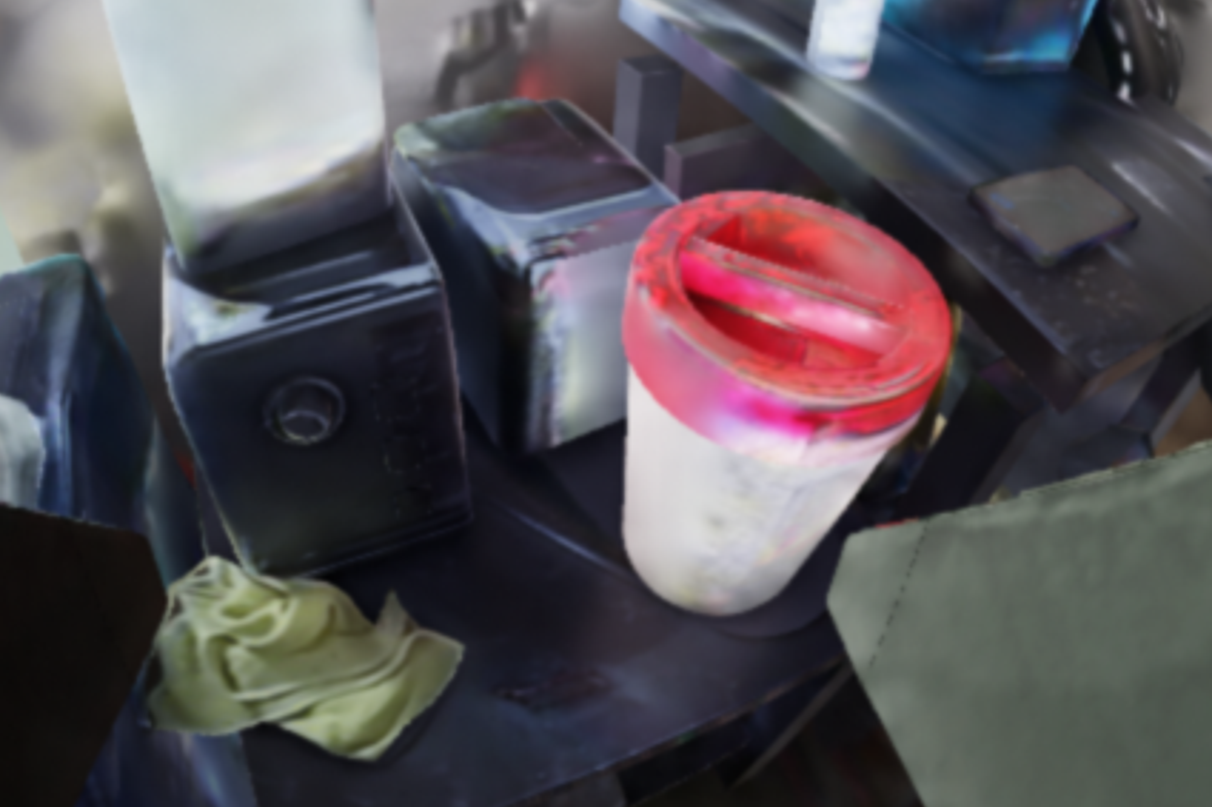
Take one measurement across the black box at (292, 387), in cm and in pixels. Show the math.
True size ≈ 15.9 cm
Endpoints: (179, 415), (453, 348)
Size in pixels = √((453 - 179)² + (415 - 348)²) = 282 px
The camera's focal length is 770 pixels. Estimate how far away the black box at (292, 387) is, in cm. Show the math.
Distance = focal length × true size / size in pixels = 770 × 15.9 / 282 = 43.4 cm
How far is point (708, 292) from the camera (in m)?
0.387
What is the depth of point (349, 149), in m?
0.411
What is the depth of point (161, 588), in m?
0.089
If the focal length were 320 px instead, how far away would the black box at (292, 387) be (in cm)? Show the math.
Distance = focal length × true size / size in pixels = 320 × 15.9 / 282 = 18.0 cm
